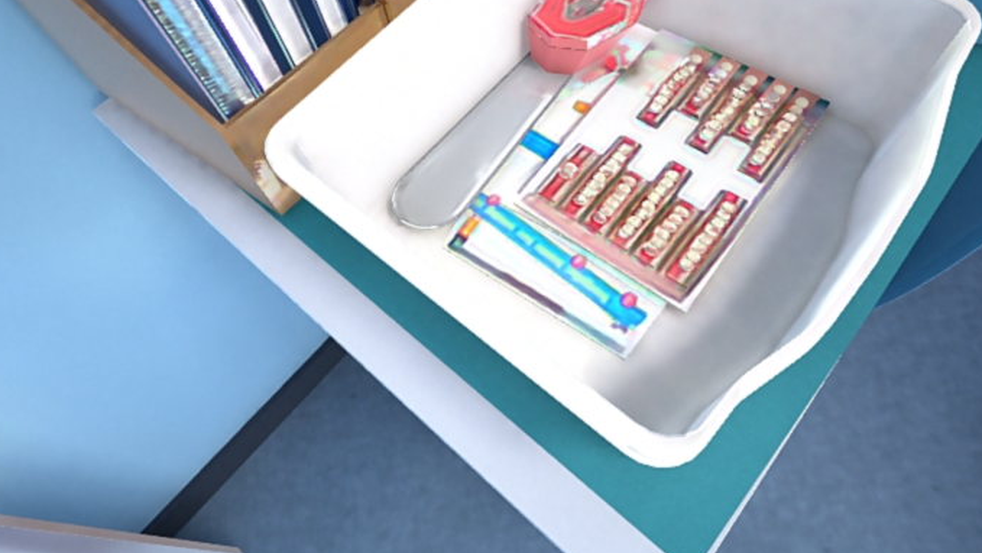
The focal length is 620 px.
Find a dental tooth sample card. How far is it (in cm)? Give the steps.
Location: (710, 164)
Edge pixels: (598, 102), (755, 211)
Apparent size = sqrt((755 - 598)^2 + (211 - 102)^2) = 191 px
Real size ≈ 13.7 cm
Distance from the camera = focal length * real size / apparent size = 620 * 13.7 / 191 = 44.5 cm
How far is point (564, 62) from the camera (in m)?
0.479
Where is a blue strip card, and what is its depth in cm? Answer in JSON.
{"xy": [517, 241], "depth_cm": 43.1}
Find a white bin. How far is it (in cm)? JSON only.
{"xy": [885, 159], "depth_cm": 38.1}
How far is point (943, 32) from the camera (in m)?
0.365
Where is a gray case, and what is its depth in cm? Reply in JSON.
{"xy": [460, 162], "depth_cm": 46.3}
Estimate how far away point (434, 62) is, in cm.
43.7
